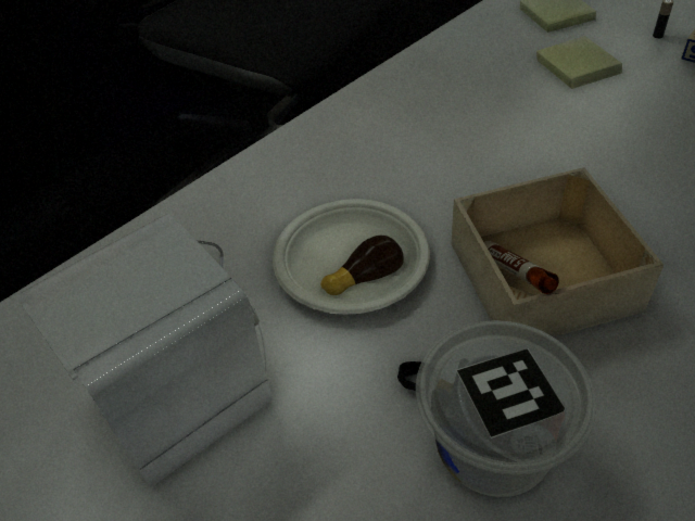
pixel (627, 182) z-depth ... 70.6 centimetres
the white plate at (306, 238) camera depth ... 67.8 centimetres
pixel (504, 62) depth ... 87.9 centimetres
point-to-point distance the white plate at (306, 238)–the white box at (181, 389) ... 25.0 centimetres
